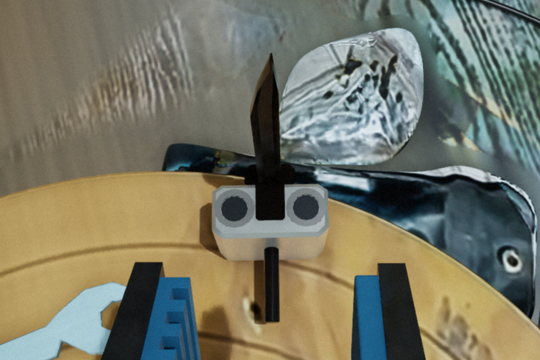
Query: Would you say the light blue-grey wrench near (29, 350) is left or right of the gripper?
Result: Left.
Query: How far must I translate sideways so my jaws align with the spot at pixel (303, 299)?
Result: 0.2 cm right.
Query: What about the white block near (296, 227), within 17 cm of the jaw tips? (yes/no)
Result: Yes.
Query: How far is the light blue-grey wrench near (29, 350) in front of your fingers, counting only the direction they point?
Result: 9.6 cm.
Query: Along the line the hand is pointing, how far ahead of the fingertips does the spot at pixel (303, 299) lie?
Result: 11.5 cm.
